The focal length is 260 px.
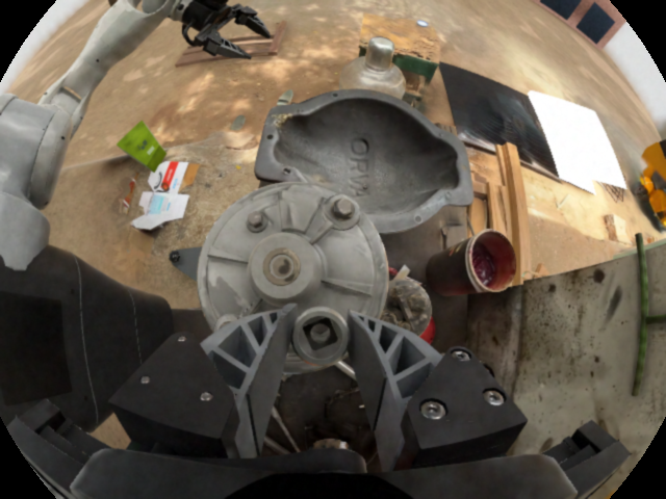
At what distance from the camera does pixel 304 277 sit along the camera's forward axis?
5.59 inches

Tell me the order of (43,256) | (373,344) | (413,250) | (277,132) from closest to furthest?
(373,344)
(43,256)
(277,132)
(413,250)

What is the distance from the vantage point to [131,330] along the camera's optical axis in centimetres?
25.8

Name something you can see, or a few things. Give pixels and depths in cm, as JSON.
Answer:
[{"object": "silvery container", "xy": [379, 61], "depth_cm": 72.1}, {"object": "silver socket", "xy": [307, 350], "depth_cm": 9.8}]

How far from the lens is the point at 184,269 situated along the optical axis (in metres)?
1.207

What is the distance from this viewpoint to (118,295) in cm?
24.3

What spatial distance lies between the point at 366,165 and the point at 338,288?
0.438 meters

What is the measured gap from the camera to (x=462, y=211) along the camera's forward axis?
1.989 ft

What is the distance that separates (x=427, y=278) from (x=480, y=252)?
0.465 ft

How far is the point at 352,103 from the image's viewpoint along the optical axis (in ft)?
1.518

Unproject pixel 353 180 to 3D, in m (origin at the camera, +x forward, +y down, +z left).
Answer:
(0.529, -0.147, -0.043)

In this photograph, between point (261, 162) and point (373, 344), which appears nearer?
point (373, 344)

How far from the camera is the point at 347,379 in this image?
1.644 ft

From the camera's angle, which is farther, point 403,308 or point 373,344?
point 403,308

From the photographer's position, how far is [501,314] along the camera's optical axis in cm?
41.8

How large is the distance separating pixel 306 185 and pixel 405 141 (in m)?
0.406

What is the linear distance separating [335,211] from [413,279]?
44.4cm

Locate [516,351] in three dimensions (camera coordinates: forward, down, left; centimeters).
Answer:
(35.0, 18.2, -32.7)
